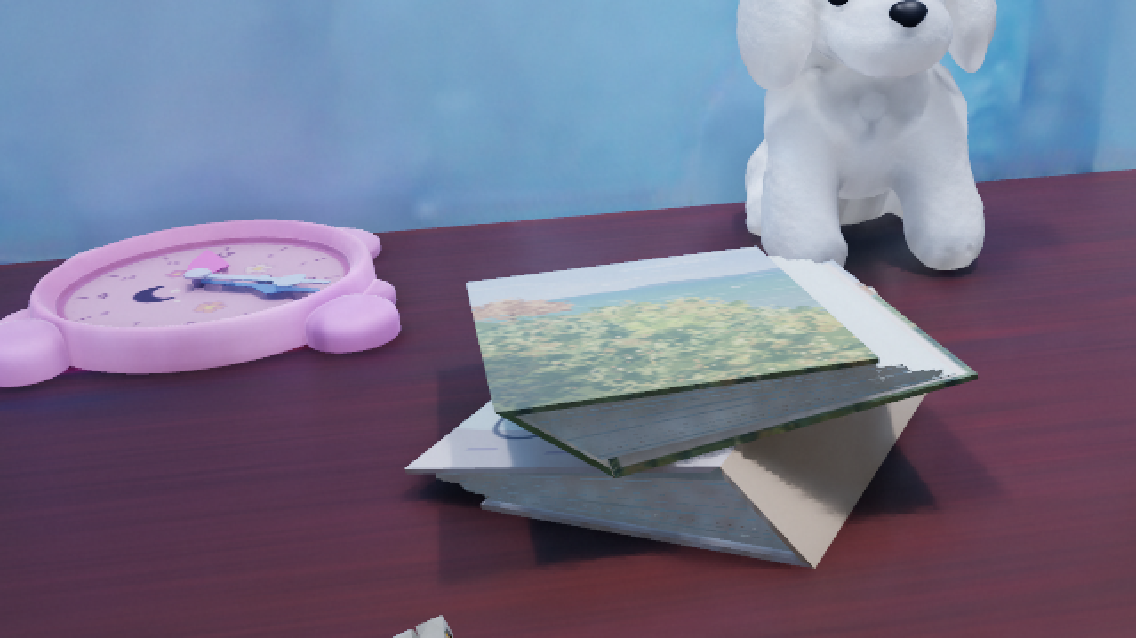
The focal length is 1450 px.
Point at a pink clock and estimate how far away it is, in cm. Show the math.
Location: (246, 274)
Opposite edges: (0, 320), (374, 276)
Size in pixels = √((374 − 0)² + (320 − 276)²) = 377 px
Actual size ≈ 18.4 cm
Depth = focal length × actual size / size in pixels = 1450 × 18.4 / 377 = 70.8 cm
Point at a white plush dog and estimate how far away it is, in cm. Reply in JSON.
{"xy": [864, 77], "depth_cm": 75.2}
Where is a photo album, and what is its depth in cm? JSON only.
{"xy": [811, 343], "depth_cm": 53.7}
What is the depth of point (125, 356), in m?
0.674
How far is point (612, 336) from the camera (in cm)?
56.2
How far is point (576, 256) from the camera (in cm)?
81.2
